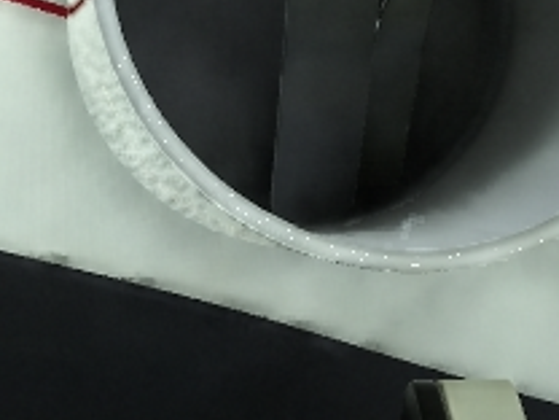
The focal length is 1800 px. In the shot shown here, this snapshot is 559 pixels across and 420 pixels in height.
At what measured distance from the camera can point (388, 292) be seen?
1.149 feet

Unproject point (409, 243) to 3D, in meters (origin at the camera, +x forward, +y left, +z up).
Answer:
(0.267, -0.019, -0.005)

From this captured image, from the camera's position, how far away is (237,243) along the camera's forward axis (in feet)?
1.137

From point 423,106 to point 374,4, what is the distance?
0.050m

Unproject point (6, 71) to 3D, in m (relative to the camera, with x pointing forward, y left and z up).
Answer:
(0.341, 0.052, 0.026)

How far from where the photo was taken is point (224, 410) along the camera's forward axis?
0.344 meters

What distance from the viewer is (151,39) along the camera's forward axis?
0.336 m

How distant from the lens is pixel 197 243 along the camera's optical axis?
0.346 metres

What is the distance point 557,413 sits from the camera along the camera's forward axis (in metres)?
0.352

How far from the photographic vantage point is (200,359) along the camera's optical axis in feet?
1.127

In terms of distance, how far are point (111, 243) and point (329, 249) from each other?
0.348 ft

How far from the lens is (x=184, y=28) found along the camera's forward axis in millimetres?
337

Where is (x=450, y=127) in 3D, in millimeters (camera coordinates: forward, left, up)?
(342, -32, 15)

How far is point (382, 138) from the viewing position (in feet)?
1.075
